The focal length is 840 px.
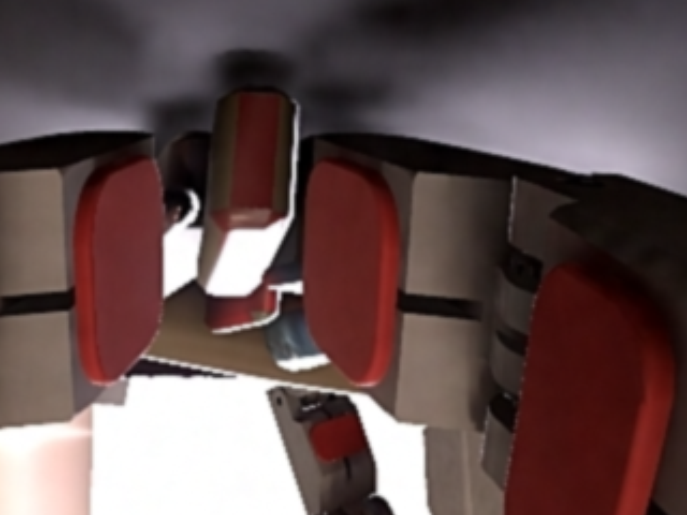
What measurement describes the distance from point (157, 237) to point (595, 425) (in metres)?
0.084

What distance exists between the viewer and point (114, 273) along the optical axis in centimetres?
11.1

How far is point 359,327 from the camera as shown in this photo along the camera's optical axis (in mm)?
116

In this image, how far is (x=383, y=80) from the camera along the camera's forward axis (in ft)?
0.559

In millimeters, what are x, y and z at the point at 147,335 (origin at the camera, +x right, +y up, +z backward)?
(-30, -12, -127)

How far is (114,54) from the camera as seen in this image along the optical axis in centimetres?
15.5

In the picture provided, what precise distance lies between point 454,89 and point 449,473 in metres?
0.194

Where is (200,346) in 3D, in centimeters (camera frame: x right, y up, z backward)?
(-5.7, -3.5, -33.0)

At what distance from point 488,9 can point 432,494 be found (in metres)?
0.243

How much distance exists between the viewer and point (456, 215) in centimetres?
10.4

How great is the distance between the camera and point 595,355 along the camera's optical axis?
2.54 inches

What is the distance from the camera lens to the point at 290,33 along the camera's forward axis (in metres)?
0.149

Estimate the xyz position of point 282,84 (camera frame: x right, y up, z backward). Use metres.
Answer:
(-0.012, 0.036, -0.173)

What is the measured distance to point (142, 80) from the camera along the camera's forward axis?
0.554 ft

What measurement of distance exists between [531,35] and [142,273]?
3.04 inches

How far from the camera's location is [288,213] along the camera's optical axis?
0.144m
